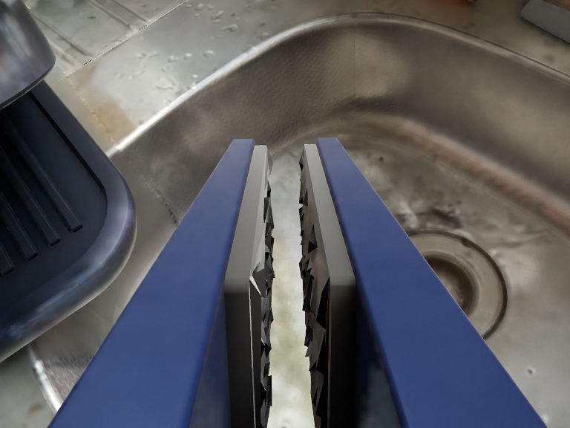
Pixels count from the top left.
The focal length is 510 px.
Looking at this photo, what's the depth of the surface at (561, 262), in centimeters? 36.3
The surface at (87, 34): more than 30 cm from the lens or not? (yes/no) yes
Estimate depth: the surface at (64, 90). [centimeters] 36.2
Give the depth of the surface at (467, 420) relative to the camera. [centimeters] 2.5
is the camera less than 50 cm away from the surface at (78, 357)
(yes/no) yes
